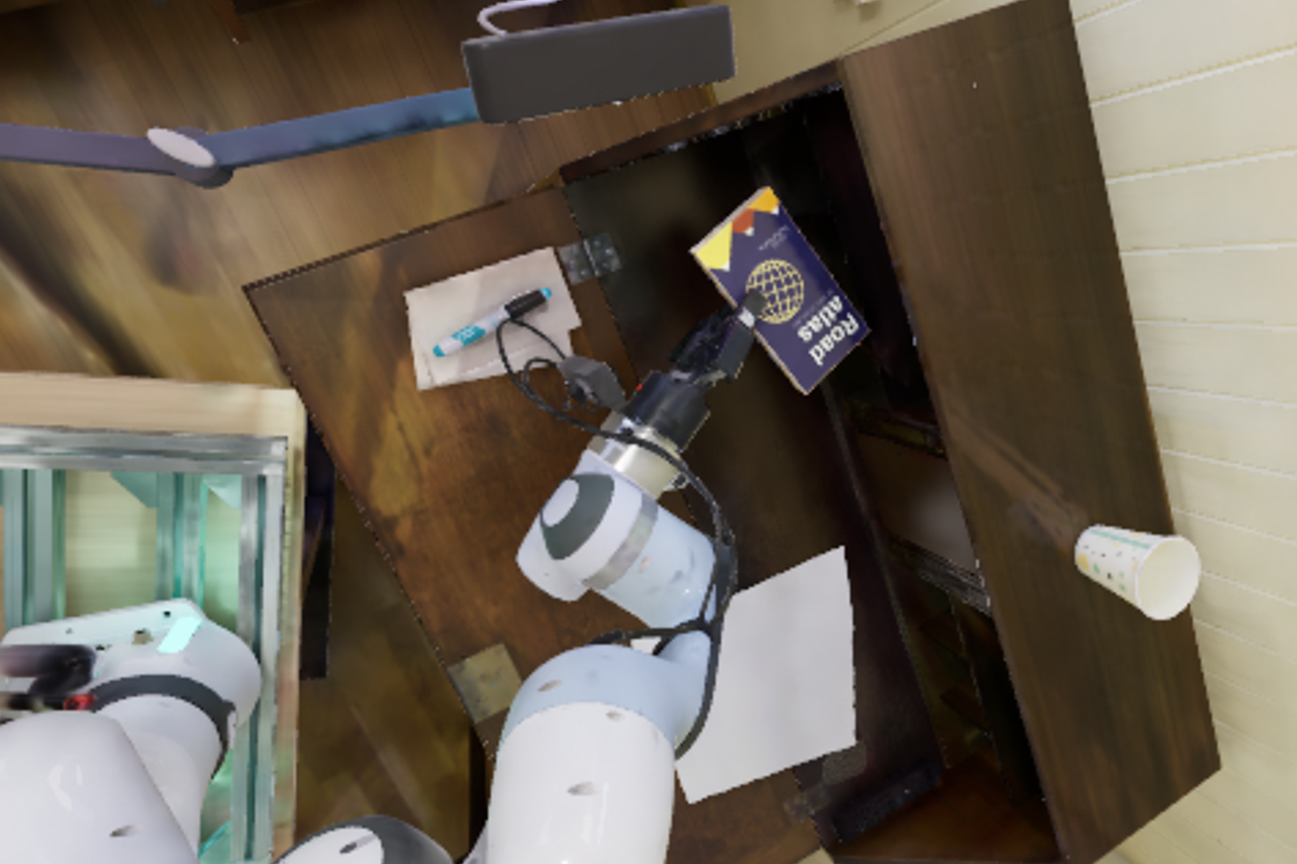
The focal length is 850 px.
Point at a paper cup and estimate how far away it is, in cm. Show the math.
Position in the image: (1122, 566)
Opposite edges: (1131, 603), (1142, 532)
Size in the image = √((1142 − 1131)² + (603 − 532)²) = 72 px
Actual size ≈ 7.7 cm
Depth = focal length × actual size / size in the image = 850 × 7.7 / 72 = 90.9 cm
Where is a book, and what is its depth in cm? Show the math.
Position in the image: (749, 256)
Opposite edges: (726, 216), (839, 361)
Size in the image = √((839 − 726)² + (361 − 216)²) = 184 px
Actual size ≈ 19.5 cm
Depth = focal length × actual size / size in the image = 850 × 19.5 / 184 = 90.1 cm
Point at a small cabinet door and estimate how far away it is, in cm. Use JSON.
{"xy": [925, 489], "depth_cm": 101.3}
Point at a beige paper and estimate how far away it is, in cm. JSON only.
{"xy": [442, 316], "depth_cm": 90.8}
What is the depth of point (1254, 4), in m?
0.73
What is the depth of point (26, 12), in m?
1.34
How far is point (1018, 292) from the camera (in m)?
0.89
